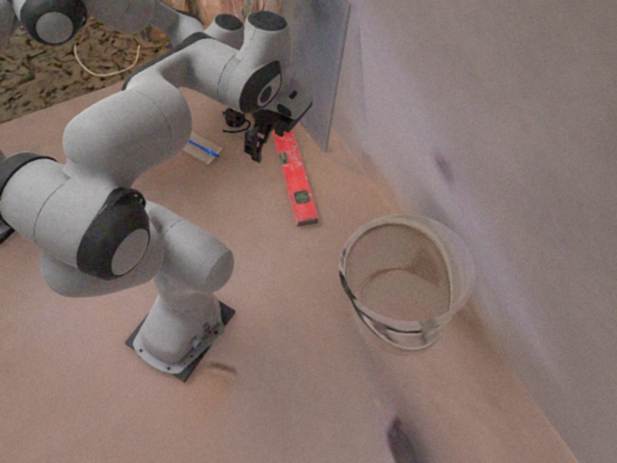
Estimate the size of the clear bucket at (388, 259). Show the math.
Real span ≈ 31.1 cm
Edges: (362, 330), (441, 223)
Span in the image = √((441 − 362)² + (330 − 223)²) = 133 px
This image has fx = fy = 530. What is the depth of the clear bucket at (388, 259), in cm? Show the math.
Depth = focal length × real span / span in the image = 530 × 31.1 / 133 = 123.9 cm
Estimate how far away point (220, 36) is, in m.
1.324
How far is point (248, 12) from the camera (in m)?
1.635
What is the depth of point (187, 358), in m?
1.232
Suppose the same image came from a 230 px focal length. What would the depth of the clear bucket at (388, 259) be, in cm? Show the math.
Depth = focal length × real span / span in the image = 230 × 31.1 / 133 = 53.8 cm
